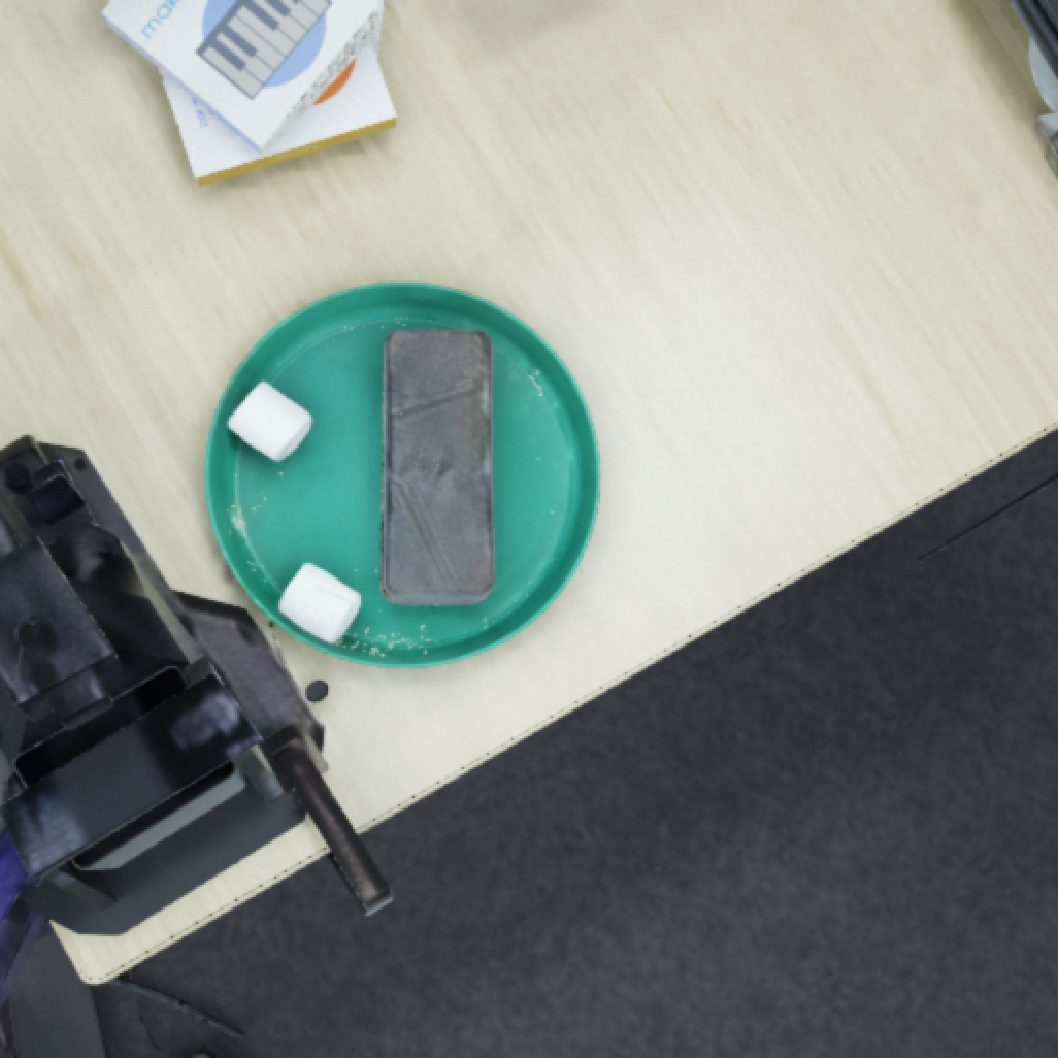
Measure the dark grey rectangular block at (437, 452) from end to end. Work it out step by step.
True span: about 12.8 cm
Edge pixels: (437, 329), (437, 605)
Apparent span = 605 - 329 = 276 px
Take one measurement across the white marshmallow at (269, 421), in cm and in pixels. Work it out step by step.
True span: about 3.4 cm
Edge pixels: (241, 402), (300, 443)
Apparent span = sqrt((300 - 241)^2 + (443 - 402)^2) = 72 px
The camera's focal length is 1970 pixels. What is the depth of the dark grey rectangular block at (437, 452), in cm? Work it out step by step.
Distance = focal length * true span / apparent span = 1970 * 12.8 / 276 = 91.4 cm
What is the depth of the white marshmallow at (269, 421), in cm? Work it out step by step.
Distance = focal length * true span / apparent span = 1970 * 3.4 / 72 = 93.0 cm
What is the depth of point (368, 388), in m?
0.940
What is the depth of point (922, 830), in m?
1.678
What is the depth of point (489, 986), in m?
1.644
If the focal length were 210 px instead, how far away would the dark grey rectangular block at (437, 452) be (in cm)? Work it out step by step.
Distance = focal length * true span / apparent span = 210 * 12.8 / 276 = 9.7 cm
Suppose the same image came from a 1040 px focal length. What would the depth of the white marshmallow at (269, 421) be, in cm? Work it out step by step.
Distance = focal length * true span / apparent span = 1040 * 3.4 / 72 = 49.1 cm
